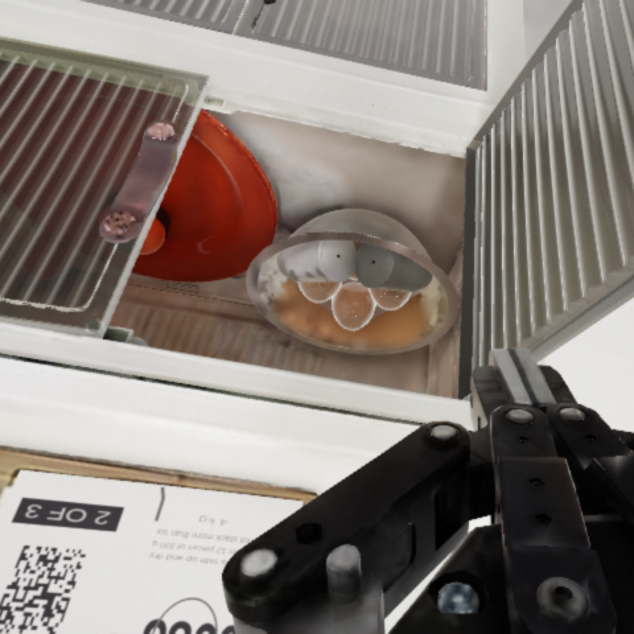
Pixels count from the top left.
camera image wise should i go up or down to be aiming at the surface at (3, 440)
Looks like down.
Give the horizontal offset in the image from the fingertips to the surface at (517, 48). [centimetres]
7.9 centimeters to the right.
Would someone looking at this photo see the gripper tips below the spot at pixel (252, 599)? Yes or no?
No.
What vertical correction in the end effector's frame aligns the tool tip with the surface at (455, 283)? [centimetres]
You'd move 8.3 centimeters down.
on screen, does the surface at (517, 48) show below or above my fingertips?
The surface at (517, 48) appears above the fingertips in the shot.
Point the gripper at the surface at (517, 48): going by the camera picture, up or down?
It's up.
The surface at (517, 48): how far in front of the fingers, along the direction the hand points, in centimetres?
Close to 36.7 centimeters.
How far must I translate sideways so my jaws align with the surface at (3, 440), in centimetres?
Should be 24.6 centimeters to the left.
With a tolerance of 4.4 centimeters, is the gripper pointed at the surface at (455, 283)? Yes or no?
No
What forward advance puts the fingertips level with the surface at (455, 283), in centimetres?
About 38.6 centimeters.
